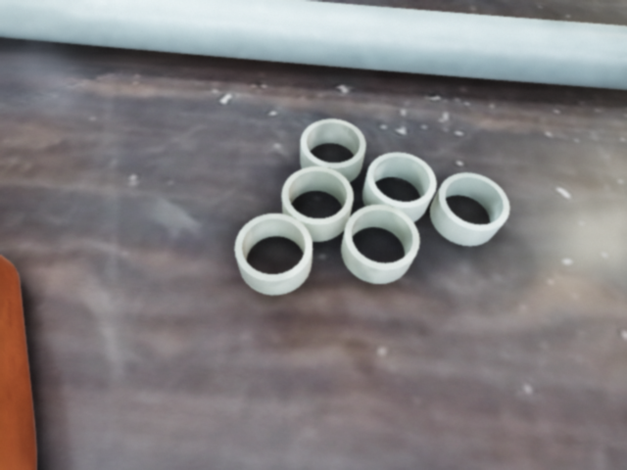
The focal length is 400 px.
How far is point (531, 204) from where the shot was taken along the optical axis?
0.132 m

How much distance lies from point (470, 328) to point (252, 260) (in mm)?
64

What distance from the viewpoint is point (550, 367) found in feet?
0.347

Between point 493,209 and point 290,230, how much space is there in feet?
0.210

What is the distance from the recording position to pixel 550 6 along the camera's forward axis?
0.190m

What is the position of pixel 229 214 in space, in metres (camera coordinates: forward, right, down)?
(0.126, -0.026, -0.006)

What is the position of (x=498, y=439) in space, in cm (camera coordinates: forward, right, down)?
(9.7, 4.5, 4.9)

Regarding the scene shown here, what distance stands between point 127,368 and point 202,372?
19 millimetres

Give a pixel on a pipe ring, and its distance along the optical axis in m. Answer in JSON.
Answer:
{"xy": [347, 129], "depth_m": 0.134}

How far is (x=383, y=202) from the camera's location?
0.386ft

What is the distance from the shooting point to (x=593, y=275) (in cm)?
12.0

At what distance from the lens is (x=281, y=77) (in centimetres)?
15.8

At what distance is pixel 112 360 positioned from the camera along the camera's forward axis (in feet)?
0.337

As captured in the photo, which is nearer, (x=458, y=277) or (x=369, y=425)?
(x=369, y=425)

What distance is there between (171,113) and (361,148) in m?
0.072

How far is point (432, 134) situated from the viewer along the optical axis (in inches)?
5.75

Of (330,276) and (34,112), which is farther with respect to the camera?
(34,112)

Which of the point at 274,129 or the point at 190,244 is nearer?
the point at 190,244
